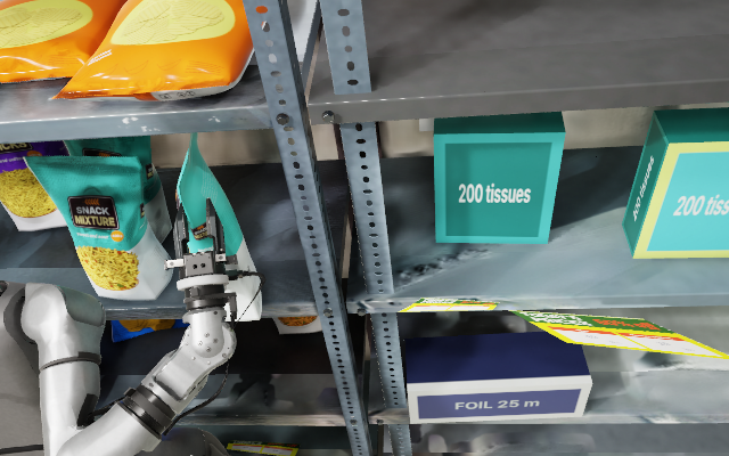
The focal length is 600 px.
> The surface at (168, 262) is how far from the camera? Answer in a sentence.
The surface at (168, 262) appears at a camera distance of 74.8 cm.
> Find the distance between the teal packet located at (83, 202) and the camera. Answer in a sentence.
The camera is separated from the teal packet located at (83, 202) by 94.5 cm.
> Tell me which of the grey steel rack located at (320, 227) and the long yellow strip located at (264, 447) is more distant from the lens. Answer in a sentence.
Of the grey steel rack located at (320, 227) and the long yellow strip located at (264, 447), the one farther from the camera is the long yellow strip.
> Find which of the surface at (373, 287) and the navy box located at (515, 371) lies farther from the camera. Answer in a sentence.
Of the surface at (373, 287) and the navy box located at (515, 371), the more distant from the viewpoint is the navy box located at (515, 371).
